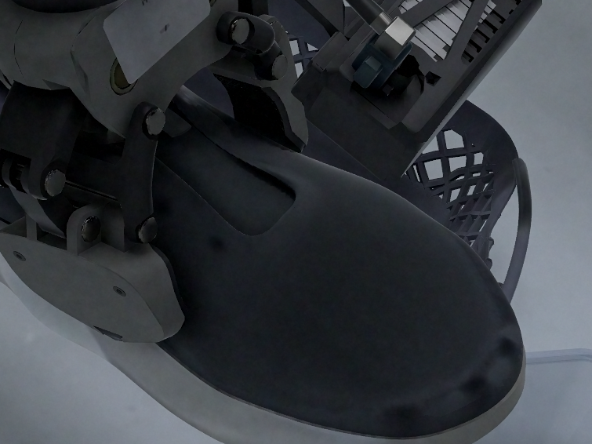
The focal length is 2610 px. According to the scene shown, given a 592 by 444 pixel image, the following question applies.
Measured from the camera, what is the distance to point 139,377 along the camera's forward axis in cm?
81.6

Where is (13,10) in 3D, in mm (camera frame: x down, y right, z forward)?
(-59, -79, 734)

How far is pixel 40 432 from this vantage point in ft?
3.25

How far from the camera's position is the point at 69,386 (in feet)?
3.34

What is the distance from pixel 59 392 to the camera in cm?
101.2

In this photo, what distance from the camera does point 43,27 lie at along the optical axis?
2.381ft

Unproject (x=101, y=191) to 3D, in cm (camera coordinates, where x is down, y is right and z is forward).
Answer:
(-0.9, -5.6, 75.7)

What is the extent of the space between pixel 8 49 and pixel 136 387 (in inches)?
12.75

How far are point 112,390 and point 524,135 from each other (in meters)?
0.37

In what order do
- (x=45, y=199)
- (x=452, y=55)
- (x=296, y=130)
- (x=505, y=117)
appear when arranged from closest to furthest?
1. (x=452, y=55)
2. (x=45, y=199)
3. (x=296, y=130)
4. (x=505, y=117)

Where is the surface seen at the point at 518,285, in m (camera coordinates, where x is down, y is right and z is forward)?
(0.030, 0.104, 1.217)

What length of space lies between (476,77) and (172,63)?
0.342 ft

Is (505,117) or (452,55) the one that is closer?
(452,55)

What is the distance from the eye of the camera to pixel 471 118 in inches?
46.40

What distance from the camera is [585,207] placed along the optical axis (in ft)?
4.26

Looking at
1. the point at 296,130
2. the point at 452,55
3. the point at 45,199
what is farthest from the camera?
the point at 296,130

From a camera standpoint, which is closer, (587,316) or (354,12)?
(354,12)

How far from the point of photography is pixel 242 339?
2.548 feet

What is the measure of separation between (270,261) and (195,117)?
6.2 cm

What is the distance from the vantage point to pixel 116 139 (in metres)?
0.76

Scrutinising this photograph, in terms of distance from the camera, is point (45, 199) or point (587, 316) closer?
point (45, 199)

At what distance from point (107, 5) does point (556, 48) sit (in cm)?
70.8

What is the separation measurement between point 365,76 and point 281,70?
0.12 metres
